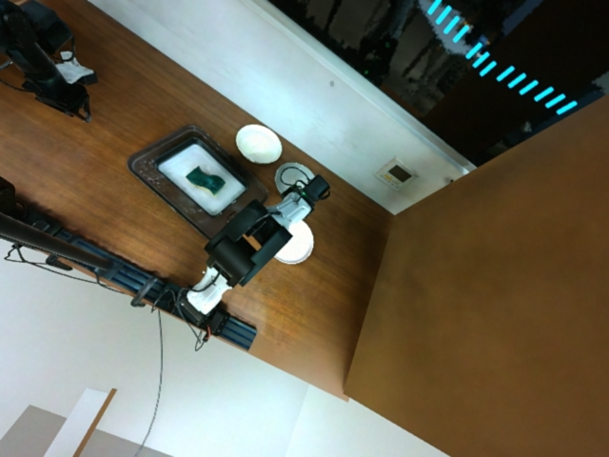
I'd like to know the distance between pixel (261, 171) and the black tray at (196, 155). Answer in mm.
Roughly 239mm.

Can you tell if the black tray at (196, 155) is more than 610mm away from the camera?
Yes.

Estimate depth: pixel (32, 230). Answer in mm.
Roughly 333mm.

